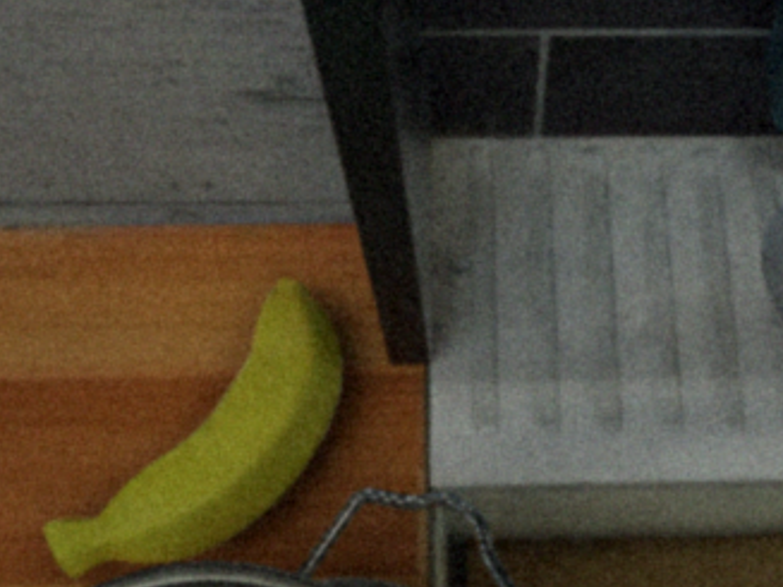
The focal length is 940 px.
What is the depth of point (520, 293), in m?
0.290
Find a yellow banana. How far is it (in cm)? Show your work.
Position in the image: (298, 377)
Endpoints: (114, 560), (335, 331)
Span in the image = √((335 - 114)² + (560 - 331)²) = 318 px
Physical span ≈ 8.3 cm
Depth = focal length · physical span / span in the image = 940 · 8.3 / 318 = 24.5 cm
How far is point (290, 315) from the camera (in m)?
0.258
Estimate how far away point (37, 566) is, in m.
0.259
